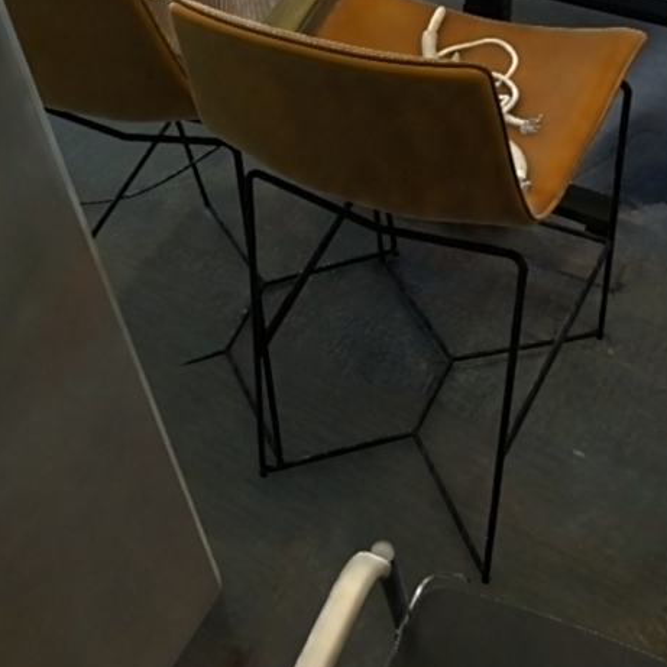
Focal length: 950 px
### I'd like to know which is nearer the camera: the surface at (316,10) or the surface at (277,78).
The surface at (277,78)

### Straight-line distance, the surface at (277,78) to the surface at (483,211)? A rough figure will do.
Around 0.26 metres

### If I drew a straight line from the tan chair near (362,120) to the surface at (588,78), how long would it be? A rough figure will do.
Around 0.40 metres

### Checking: how far is the tan chair near (362,120) from my camera right now? A rough figure will do.
Around 0.93 metres

### camera to the surface at (220,96) distance pls
A rough figure will do.
Around 1.02 metres

### Need depth of the surface at (588,78) from the camera. A rough figure will do.
Around 1.18 metres

### What's the z-distance of the surface at (483,211) from the camera? A rough figure will do.
Around 1.00 metres

